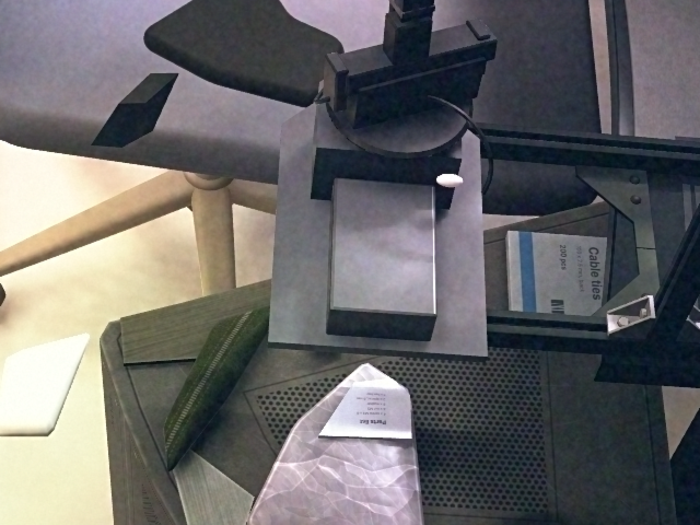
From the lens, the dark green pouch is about 124 cm away.
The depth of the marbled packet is 122 cm.
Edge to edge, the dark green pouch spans 4 cm.
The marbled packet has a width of 6 cm.
